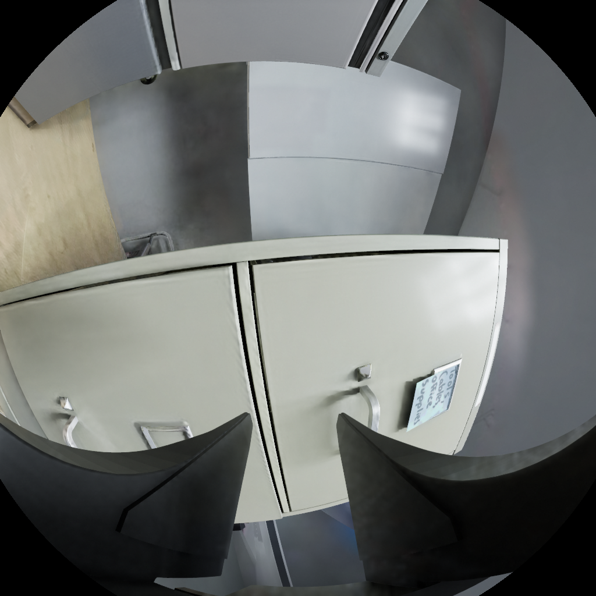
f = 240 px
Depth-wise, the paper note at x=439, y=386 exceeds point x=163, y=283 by 9.1 centimeters.
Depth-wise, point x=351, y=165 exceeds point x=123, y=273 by 54.8 centimeters.
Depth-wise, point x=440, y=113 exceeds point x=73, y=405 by 42.5 centimeters.
